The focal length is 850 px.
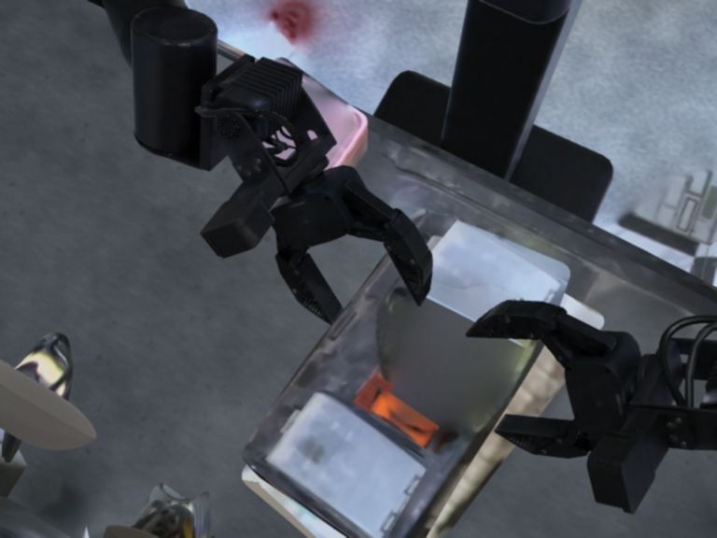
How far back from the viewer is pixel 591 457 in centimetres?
62.8

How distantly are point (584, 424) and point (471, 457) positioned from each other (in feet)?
0.361

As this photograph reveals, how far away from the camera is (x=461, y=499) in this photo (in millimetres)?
895

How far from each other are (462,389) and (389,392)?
70 millimetres

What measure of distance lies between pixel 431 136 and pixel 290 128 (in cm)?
130.4

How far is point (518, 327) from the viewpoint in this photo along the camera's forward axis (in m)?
0.747

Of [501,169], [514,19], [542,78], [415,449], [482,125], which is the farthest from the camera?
[501,169]

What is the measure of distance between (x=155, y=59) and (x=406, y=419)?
15.43 inches

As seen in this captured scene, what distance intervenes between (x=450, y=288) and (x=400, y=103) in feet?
4.105

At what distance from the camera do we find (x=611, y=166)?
6.496 ft

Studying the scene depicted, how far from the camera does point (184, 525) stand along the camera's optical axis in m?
0.651

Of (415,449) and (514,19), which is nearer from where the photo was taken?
(415,449)

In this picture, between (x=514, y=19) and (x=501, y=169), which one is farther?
(x=501, y=169)

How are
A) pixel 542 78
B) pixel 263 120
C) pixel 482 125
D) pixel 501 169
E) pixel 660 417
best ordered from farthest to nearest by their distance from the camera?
pixel 501 169 > pixel 482 125 > pixel 542 78 > pixel 263 120 > pixel 660 417

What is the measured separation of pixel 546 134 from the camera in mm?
2001

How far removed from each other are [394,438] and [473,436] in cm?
7.4

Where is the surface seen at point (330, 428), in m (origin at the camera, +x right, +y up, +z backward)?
(-0.025, -0.147, -0.786)

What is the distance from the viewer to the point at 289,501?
896 millimetres

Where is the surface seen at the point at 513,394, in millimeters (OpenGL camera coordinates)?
(147, -119, -807)

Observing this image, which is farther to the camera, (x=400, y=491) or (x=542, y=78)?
(x=542, y=78)

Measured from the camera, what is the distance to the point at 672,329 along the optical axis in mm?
724

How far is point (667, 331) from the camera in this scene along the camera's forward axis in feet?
2.376

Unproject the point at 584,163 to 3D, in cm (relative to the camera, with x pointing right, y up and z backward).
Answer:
(52.5, 24.4, -197.3)
